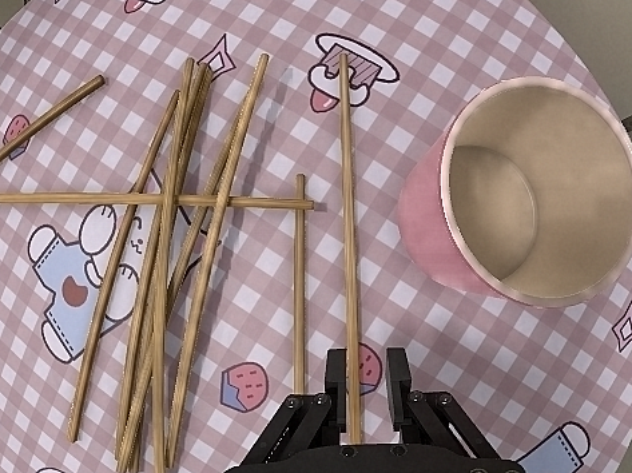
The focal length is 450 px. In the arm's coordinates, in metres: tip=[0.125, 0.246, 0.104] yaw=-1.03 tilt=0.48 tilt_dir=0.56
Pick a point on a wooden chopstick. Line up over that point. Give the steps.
Wooden chopstick: pixel (356, 396)
Spot straight below the gripper: (359, 333)
Gap right in the picture ≈ -0.001 m
Gap up in the picture ≈ -0.034 m
Picture right, in the arm's axes = (cos(yaw), sin(yaw)) = (cos(-1.03), sin(-1.03)) = (0.515, -0.857)
Picture up, in the arm's axes = (-sin(yaw), cos(yaw)) = (0.857, 0.515)
Move = gap right × picture right + gap up × picture up = -0.001 × (0.515, -0.857) + (-0.034) × (0.857, 0.515) = (-0.030, -0.017) m
Target = tip + move = (0.125, 0.246) + (-0.030, -0.017) = (0.095, 0.229) m
Distance to move = √((-0.030)² + (-0.017)²) = 0.034 m
Lined up before moving (within 0.02 m)? 0.034 ≥ 0.02, so no
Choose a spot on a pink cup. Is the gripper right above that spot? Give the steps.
Pink cup: pixel (553, 235)
Spot straight below the gripper: (359, 333)
Gap right in the picture ≈ 0.102 m
Gap up in the picture ≈ 0.058 m
Picture right, in the arm's axes = (cos(yaw), sin(yaw)) = (cos(-1.03), sin(-1.03)) = (0.515, -0.857)
Picture up, in the arm's axes = (-sin(yaw), cos(yaw)) = (0.857, 0.515)
Move = gap right × picture right + gap up × picture up = 0.102 × (0.515, -0.857) + 0.058 × (0.857, 0.515) = (0.102, -0.058) m
Target = tip + move = (0.125, 0.246) + (0.102, -0.058) = (0.227, 0.188) m
Distance to move = √(0.102² + (-0.058)²) = 0.117 m
Lined up (within 0.02 m)? 0.117 ≥ 0.02, so no
